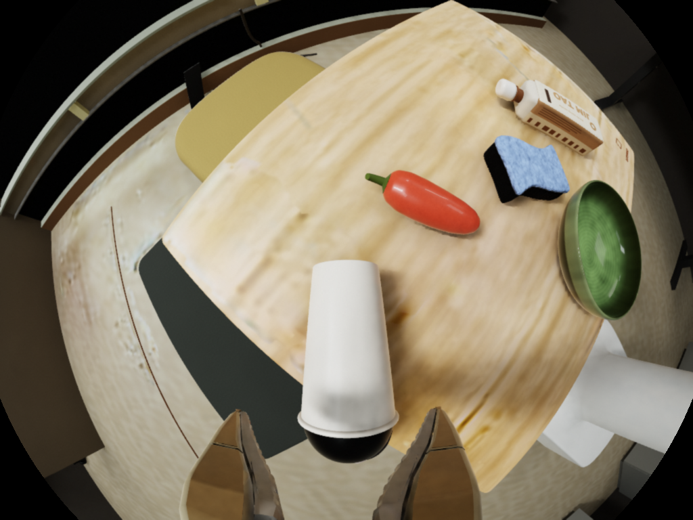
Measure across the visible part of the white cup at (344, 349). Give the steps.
Real span ~ 7.0 cm
Endpoints: (305, 349), (388, 349)
Span in the image = 388 - 305 = 83 px
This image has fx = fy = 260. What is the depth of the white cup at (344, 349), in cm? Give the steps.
Distance = focal length * real span / span in the image = 260 * 7.0 / 83 = 21.9 cm
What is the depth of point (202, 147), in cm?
68.4
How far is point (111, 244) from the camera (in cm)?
76.2
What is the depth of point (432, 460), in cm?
6.9
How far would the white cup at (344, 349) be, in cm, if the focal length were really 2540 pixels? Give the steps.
Distance = focal length * real span / span in the image = 2540 * 7.0 / 83 = 214.2 cm
